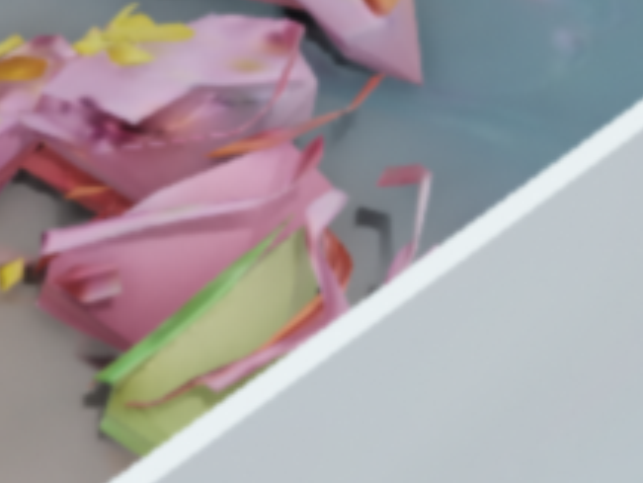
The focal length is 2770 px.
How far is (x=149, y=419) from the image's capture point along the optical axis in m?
1.059

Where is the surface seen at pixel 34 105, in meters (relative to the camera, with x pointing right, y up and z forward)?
(-0.119, 0.056, 1.142)

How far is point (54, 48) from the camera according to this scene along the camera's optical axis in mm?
1159

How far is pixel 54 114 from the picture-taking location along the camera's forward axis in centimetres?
112.0

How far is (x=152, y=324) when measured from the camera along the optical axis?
109.7 cm

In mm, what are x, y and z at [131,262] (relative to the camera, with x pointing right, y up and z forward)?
(-75, -8, 1092)

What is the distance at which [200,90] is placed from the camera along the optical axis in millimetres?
1121

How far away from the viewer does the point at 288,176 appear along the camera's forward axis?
1.098 m

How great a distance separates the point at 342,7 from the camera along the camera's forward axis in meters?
1.187

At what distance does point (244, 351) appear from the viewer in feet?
3.546

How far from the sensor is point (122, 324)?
1.093m
